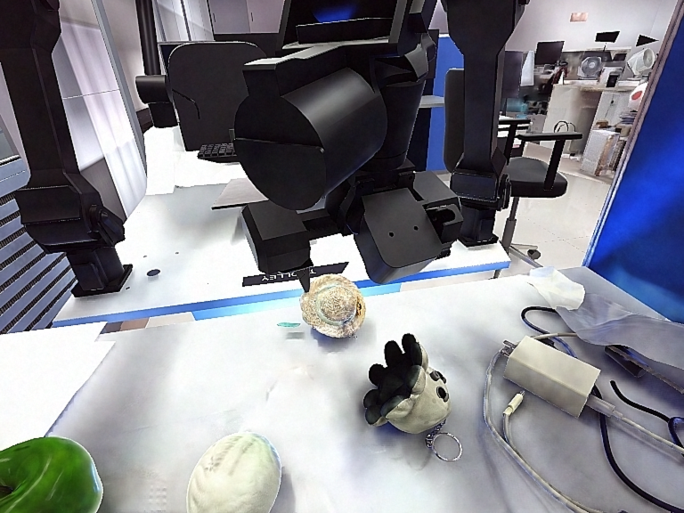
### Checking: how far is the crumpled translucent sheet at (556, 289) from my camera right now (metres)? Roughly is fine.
0.42

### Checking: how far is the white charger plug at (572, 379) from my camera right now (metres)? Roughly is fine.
0.31

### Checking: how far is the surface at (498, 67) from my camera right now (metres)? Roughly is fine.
0.40

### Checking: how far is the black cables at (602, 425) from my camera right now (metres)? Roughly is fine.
0.30

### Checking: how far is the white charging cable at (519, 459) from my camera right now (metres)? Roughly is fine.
0.26

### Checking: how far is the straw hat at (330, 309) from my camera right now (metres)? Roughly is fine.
0.38

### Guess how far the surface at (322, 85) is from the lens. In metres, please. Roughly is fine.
0.16

